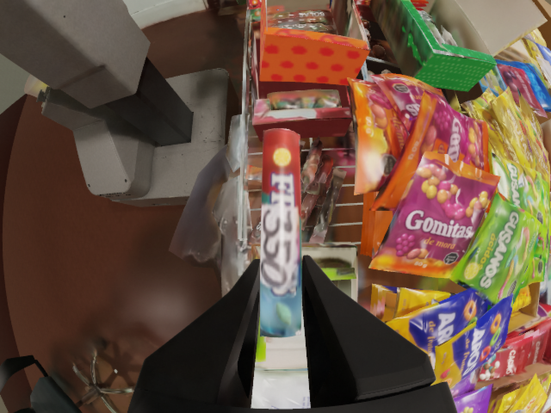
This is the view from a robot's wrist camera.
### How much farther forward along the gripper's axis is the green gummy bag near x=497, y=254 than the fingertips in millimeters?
44

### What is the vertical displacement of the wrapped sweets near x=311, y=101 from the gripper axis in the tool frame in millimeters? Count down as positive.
-57

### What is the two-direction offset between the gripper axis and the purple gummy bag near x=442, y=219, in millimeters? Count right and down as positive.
[147, 19]

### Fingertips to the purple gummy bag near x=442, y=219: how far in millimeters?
164

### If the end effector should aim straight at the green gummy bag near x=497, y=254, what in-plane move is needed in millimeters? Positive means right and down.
[227, 47]

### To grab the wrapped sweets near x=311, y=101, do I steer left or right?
right

